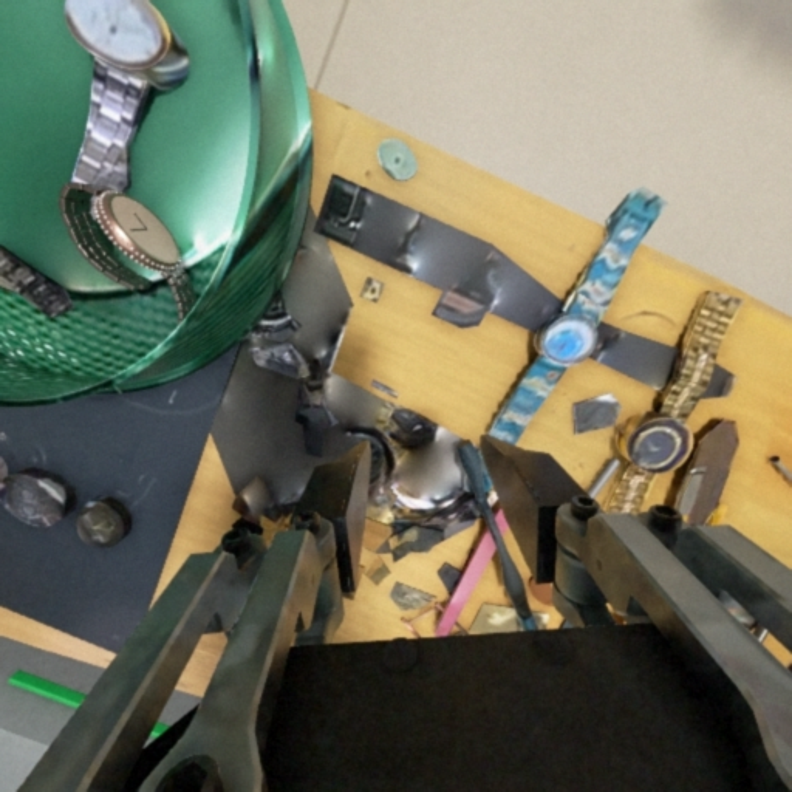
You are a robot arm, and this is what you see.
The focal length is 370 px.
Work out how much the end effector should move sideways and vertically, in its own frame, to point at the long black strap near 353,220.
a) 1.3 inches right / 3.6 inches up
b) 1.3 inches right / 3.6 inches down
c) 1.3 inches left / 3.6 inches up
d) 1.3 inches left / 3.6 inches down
c) 1.3 inches left / 3.6 inches up

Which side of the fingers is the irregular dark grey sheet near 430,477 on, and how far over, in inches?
0.4 inches right.

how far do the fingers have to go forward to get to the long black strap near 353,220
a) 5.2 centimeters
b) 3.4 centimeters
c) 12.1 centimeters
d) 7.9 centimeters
d) 7.9 centimeters

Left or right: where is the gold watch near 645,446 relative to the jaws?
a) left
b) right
b) right

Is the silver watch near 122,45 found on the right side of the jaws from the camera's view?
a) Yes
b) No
b) No

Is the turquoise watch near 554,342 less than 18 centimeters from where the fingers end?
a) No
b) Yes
b) Yes

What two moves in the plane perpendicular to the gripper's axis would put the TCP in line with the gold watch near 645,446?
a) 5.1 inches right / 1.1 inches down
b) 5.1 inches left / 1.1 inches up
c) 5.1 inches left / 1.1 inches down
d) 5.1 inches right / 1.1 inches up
a) 5.1 inches right / 1.1 inches down

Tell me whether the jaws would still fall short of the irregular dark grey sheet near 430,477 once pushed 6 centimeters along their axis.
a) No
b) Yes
b) Yes

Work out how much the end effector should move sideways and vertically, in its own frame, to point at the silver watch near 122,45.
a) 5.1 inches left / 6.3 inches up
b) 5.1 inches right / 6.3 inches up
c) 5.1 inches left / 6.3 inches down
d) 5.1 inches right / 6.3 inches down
a) 5.1 inches left / 6.3 inches up

